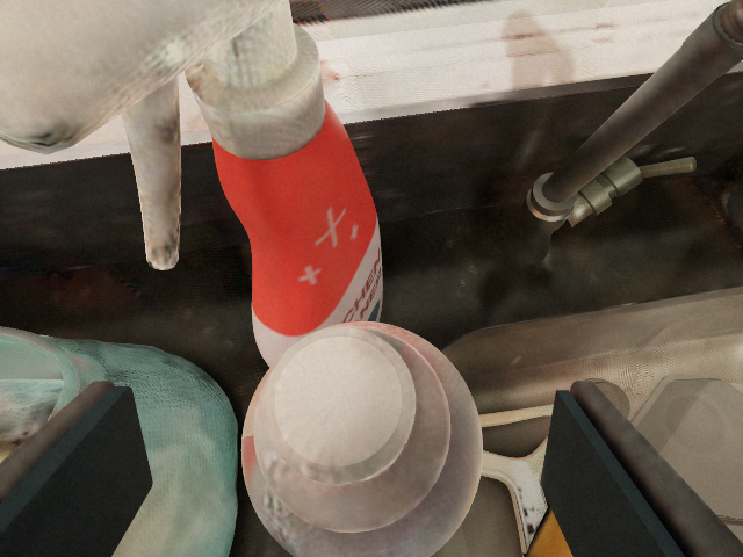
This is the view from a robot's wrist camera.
Relative to the jaws, the side-to-side position of the faucet handle @ x=621, y=168 is 6.5 inches right.
Relative to the jaws, the side-to-side position of point x=166, y=533 is 3.9 inches left.
Relative to the jaws, the side-to-side position of point x=244, y=58 is 0.9 inches left.
Relative to the jaws, the side-to-side position of point x=455, y=471 is 0.9 inches right.
